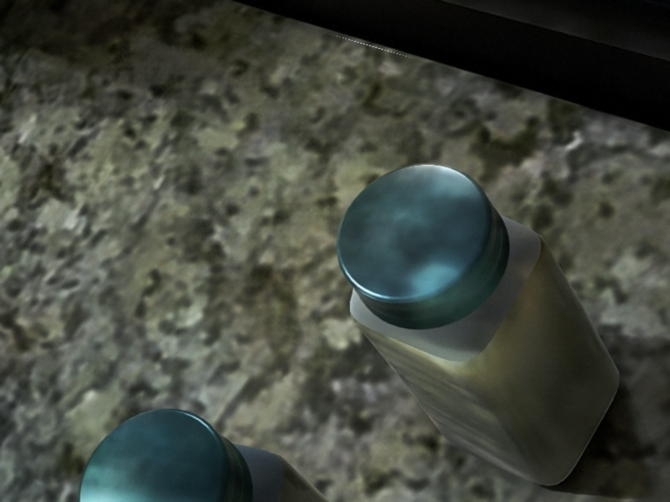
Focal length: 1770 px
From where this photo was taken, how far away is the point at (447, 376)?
488 mm
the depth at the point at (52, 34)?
723 mm
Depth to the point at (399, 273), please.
461 mm
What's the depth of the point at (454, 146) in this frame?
622 mm
